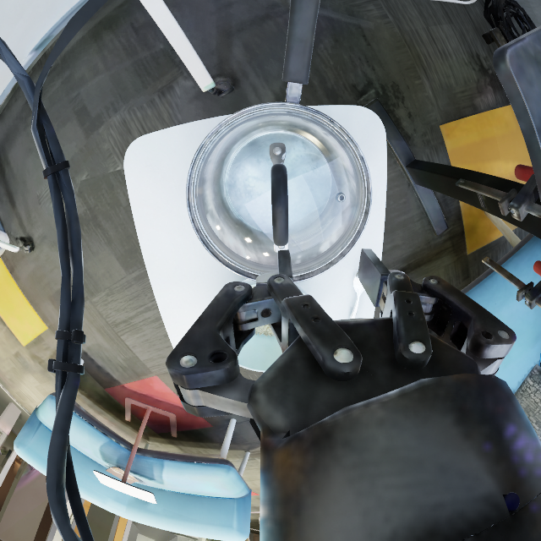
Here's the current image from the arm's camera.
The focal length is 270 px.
Q1. Depth check: is the surface at (160, 221) in front of the glass pot lid at (314, 215) from the camera's point of view? Reply YES or NO.
A1. NO

Q2. The silver pot at (293, 55) is how far from the camera? Round it. Tell me briefly.
A2. About 17 cm from the camera.

Q3. how far behind the surface at (97, 44), depth-wise, is the surface at (139, 314)? Round it. Tell me briefly.
A3. The gap is 57 cm.

Q4. How far does the surface at (414, 96) lie from the point of view of this shot? Round it. Tell me briefly.
A4. Roughly 74 cm from the viewpoint.

Q5. Is the surface at (347, 341) nearer than 4 cm to the camera or not? Reply YES or NO.
A5. NO

Q6. depth from camera for the surface at (486, 286)
Round it. Tell me briefly.
A6. I'd say 63 cm.

